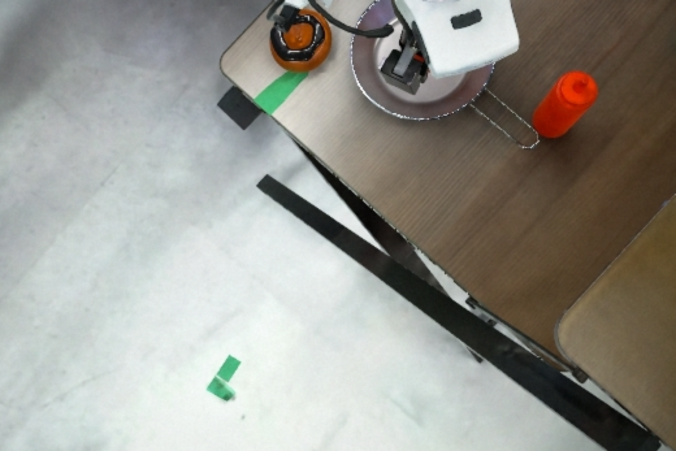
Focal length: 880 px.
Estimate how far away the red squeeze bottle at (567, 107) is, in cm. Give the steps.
Physical span ~ 3.4 cm
Edge pixels: (549, 89), (578, 118)
Span in the image = sqrt((578 - 549)**2 + (118 - 89)**2) = 41 px
Distance from the camera = focal length * physical span / span in the image = 880 * 3.4 / 41 = 73.0 cm
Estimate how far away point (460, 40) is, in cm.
61.4
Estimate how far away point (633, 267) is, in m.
0.67
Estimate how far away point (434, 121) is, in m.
0.84
